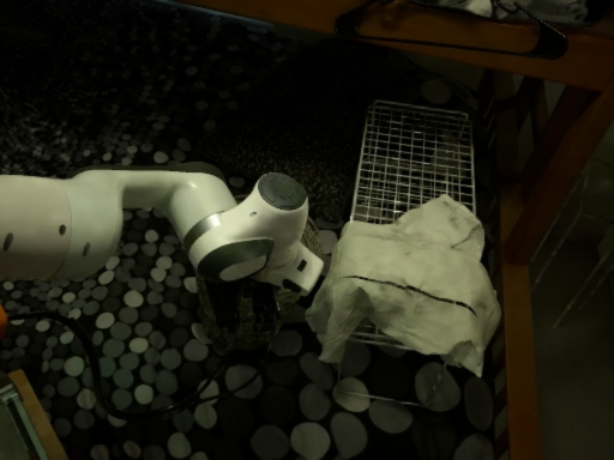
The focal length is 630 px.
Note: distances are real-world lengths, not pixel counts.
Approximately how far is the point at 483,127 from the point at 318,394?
1.176 metres

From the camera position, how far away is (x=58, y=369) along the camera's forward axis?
4.463ft

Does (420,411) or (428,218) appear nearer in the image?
(428,218)

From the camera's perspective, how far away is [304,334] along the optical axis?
1.452 metres

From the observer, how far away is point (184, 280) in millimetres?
1522

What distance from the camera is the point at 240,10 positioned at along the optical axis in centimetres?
117.7

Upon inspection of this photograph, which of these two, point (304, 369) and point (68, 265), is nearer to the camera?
point (68, 265)

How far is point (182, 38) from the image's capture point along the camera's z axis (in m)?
2.232

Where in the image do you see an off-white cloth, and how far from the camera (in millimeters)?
(455, 237), 1230 millimeters

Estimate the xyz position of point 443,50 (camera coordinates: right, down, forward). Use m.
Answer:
(0.252, -0.332, 1.163)

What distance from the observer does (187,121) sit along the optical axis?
74.85 inches

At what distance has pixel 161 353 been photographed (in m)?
1.394

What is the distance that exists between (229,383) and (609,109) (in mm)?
944

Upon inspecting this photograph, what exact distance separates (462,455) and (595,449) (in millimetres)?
1187

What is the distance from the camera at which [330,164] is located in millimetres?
1718

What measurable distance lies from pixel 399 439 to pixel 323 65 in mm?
1146

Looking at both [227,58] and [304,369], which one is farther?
[227,58]

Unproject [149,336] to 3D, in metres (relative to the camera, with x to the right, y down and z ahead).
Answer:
(-0.354, 0.238, 1.406)

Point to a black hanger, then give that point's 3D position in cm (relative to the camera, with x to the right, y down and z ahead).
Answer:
(553, 38), at (36.6, -28.4, 93.1)
